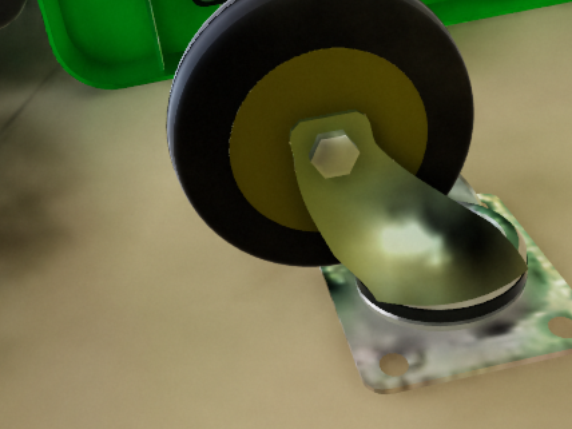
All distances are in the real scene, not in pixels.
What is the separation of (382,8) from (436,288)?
0.286 feet

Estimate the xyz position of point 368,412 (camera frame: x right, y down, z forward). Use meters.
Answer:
(0.025, 0.059, 0.251)

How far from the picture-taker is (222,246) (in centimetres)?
33.8

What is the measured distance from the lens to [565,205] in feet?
1.09

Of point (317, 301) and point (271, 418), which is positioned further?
point (317, 301)

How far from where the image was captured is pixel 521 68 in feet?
1.46

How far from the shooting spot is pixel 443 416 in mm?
246

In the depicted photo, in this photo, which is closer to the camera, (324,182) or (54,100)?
(324,182)

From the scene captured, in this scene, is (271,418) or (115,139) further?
(115,139)

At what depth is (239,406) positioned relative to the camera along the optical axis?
0.26m

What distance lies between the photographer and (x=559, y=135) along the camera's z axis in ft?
1.24

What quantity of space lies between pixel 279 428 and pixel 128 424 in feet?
0.16

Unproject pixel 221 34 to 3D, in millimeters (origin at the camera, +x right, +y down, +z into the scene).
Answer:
(-18, -49, 231)

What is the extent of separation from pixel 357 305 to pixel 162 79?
0.825ft

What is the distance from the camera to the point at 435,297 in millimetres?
264

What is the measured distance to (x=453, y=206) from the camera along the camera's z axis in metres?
0.26

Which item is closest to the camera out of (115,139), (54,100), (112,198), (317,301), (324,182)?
(324,182)

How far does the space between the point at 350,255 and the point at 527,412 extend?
69mm

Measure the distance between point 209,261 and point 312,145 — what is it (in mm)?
102

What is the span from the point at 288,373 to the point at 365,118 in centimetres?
8.6

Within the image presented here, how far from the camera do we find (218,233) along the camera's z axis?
0.26 m

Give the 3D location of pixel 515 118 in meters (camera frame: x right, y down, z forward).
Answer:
(0.108, -0.045, 0.399)

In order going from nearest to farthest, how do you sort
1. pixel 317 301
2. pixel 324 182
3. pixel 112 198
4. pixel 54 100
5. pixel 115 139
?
1. pixel 324 182
2. pixel 317 301
3. pixel 112 198
4. pixel 115 139
5. pixel 54 100
